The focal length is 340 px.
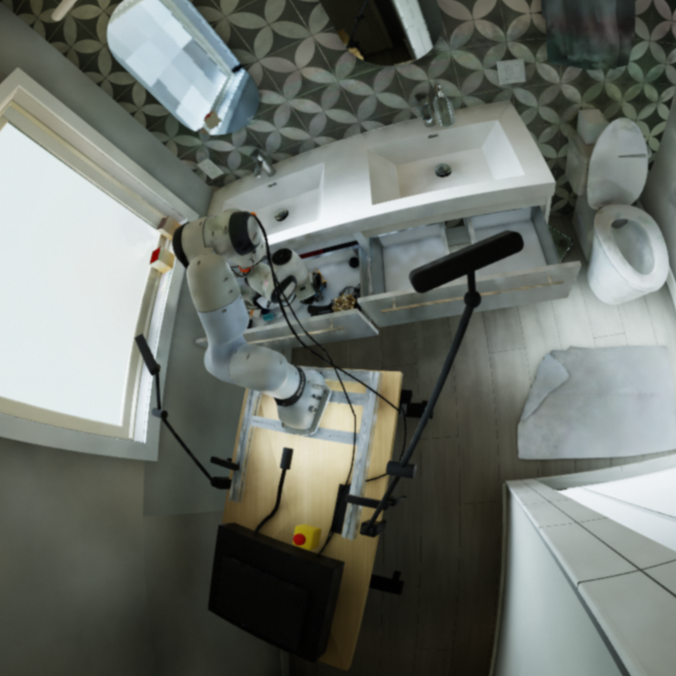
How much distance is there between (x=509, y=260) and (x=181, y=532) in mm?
1661

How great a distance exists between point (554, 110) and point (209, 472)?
7.208ft

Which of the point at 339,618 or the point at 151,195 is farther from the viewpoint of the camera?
the point at 151,195

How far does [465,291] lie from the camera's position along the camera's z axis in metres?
1.040

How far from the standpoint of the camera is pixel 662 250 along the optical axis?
100.5cm

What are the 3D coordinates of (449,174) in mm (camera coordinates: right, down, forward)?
(445, -650, 1204)

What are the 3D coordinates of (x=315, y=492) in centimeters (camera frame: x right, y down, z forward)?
(-7.4, 50.8, 104.4)

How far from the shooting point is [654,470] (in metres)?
1.025

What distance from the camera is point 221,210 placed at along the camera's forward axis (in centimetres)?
151.8

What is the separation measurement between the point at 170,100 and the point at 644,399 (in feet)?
8.401

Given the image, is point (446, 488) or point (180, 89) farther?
point (446, 488)

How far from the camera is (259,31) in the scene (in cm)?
82.8

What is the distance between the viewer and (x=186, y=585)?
1.059 meters

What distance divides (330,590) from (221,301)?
0.870 meters

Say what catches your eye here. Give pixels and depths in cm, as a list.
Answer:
- bath mat [592,411]: 132.4 cm
- black rectangular panel [244,582]: 90.7 cm
- small beige box [164,257]: 126.9 cm

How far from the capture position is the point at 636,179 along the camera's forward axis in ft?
3.390

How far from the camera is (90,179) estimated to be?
100.4 centimetres

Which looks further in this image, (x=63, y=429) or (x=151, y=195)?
(x=151, y=195)
